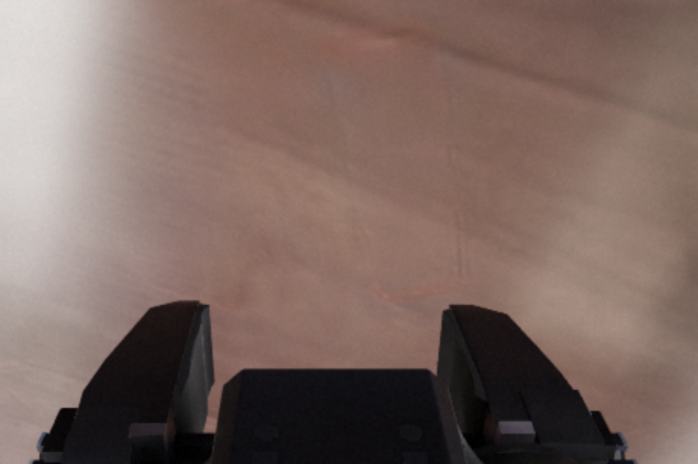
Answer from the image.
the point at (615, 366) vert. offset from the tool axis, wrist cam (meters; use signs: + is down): 0.100
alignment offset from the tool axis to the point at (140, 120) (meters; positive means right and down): -0.063, -0.007
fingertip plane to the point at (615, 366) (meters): 0.121
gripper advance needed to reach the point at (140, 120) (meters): 0.122
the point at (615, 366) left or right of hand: right
